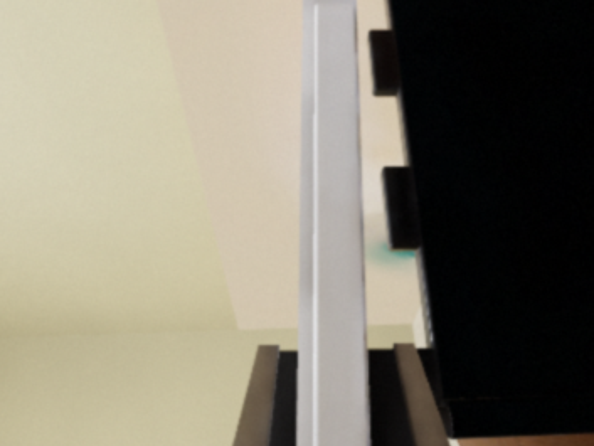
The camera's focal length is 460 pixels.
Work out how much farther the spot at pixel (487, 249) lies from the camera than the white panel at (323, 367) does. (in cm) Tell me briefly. 21.1cm behind.
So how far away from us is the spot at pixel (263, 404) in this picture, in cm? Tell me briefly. Roughly 9.2cm from the viewpoint.
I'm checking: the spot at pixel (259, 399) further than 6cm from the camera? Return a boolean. true
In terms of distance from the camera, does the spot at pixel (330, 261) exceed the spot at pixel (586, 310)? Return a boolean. false
